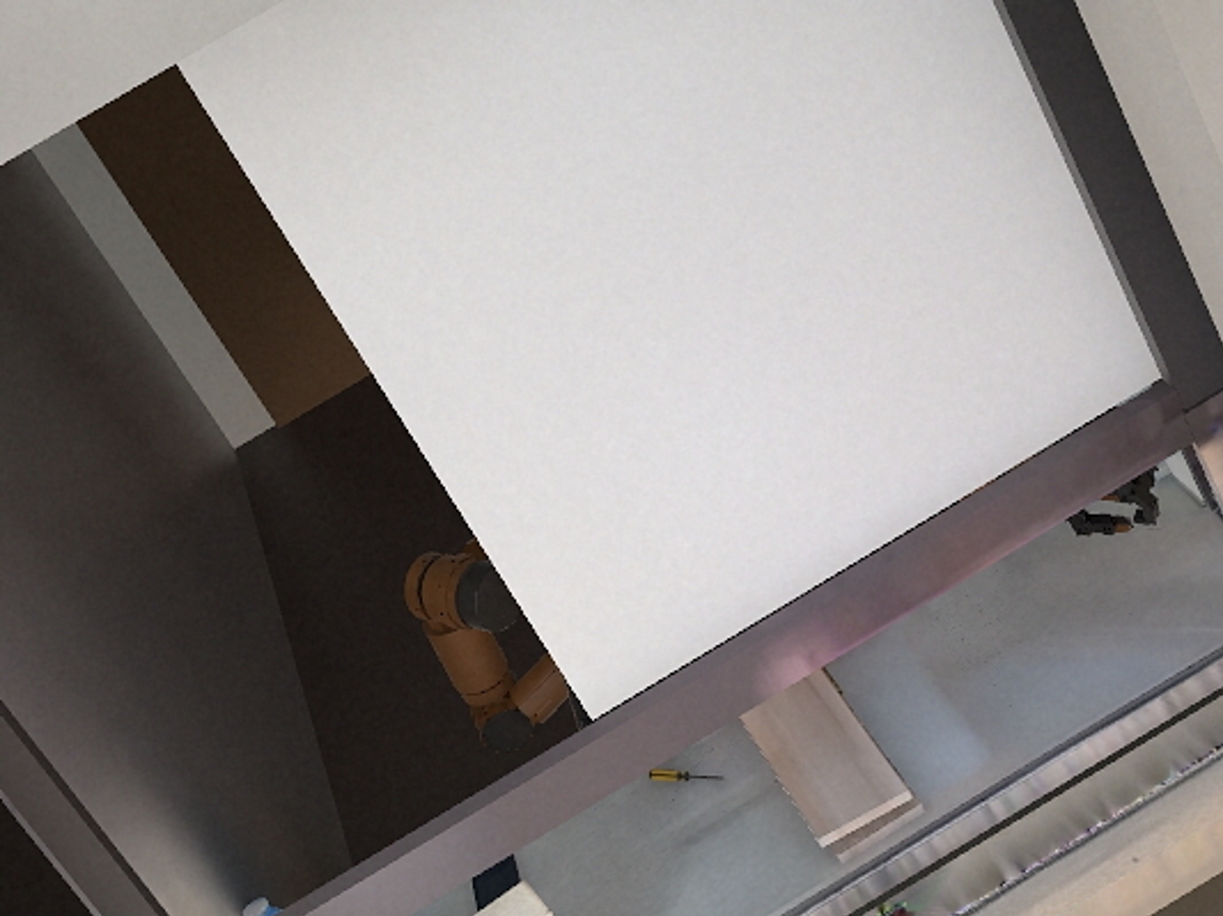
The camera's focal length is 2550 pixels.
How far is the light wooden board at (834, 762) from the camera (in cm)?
428.3
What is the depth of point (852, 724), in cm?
431.2
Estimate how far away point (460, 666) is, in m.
4.606
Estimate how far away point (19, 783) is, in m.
3.523
